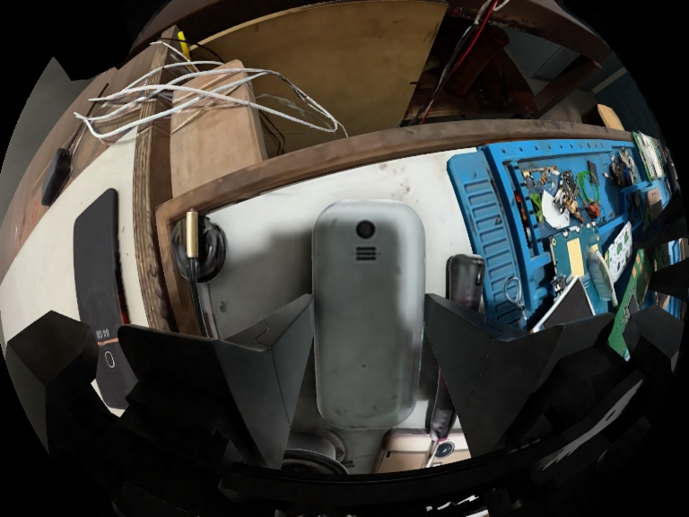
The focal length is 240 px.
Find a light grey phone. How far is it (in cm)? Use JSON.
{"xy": [350, 376], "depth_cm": 10.3}
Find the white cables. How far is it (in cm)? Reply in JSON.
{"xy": [146, 119], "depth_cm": 10.9}
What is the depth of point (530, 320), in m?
0.11
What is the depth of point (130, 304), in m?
0.12
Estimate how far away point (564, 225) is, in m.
0.11
